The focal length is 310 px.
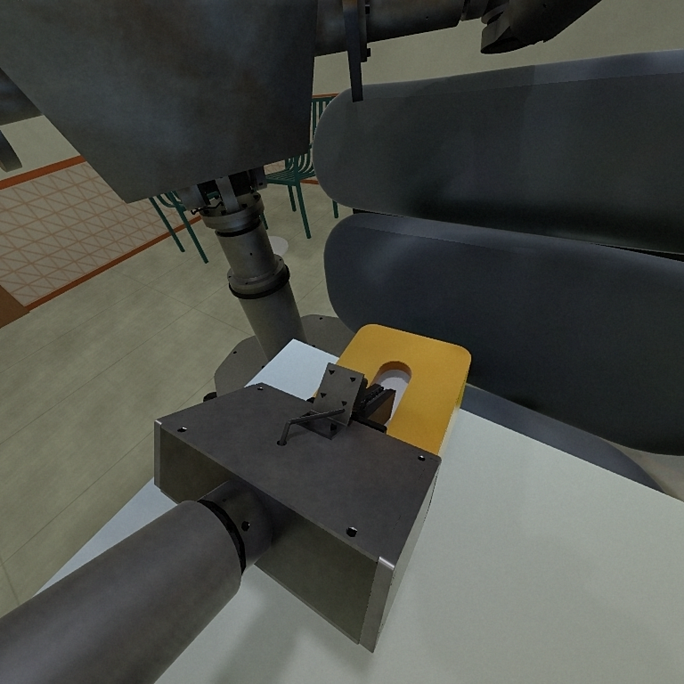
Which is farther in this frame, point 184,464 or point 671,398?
point 671,398

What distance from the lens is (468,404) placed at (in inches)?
28.09

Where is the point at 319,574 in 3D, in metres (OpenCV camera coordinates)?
(-0.009, 0.095, 0.125)

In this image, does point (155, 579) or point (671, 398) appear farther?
point (671, 398)

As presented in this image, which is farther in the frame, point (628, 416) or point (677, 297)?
point (628, 416)

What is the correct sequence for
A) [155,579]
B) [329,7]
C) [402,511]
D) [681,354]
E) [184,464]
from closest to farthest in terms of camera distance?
[155,579]
[402,511]
[184,464]
[329,7]
[681,354]

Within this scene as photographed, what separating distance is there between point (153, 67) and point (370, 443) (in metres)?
0.403

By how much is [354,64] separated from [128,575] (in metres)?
0.513

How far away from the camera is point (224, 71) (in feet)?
1.090

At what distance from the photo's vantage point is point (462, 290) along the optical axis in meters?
0.580

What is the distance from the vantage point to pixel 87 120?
32.2 cm

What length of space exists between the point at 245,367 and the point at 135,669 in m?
1.026

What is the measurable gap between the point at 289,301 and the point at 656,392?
0.696m

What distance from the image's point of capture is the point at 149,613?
9.0 cm

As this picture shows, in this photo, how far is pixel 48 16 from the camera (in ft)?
0.788

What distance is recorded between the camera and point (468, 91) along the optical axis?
1.499 feet

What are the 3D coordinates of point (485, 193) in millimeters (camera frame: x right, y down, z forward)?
(221, -227, 472)

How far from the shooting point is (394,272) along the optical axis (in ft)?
2.176

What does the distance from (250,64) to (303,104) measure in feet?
0.299

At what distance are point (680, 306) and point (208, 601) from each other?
585 millimetres

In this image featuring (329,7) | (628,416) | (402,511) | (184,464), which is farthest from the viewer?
(628,416)

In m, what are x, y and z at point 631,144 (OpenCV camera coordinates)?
(0.353, -0.241, 0.376)

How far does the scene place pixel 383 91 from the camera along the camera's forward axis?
20.78 inches
